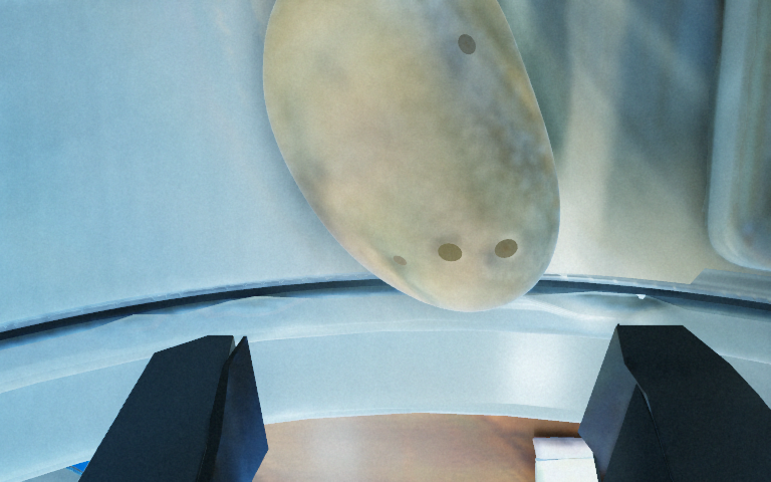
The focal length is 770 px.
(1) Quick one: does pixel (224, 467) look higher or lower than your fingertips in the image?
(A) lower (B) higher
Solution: A
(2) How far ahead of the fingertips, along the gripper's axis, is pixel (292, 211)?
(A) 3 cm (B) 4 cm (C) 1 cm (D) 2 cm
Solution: B
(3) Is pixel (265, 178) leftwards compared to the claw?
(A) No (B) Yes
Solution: B
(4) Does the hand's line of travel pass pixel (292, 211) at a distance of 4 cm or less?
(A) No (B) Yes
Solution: B
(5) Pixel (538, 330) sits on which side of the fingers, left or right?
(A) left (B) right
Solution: B
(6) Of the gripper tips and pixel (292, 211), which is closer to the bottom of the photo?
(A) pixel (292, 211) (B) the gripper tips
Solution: B
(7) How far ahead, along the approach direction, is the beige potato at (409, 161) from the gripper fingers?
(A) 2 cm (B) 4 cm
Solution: A
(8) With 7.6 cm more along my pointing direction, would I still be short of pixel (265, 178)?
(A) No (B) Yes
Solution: A
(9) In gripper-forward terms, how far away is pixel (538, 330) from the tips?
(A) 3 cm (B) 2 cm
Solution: A
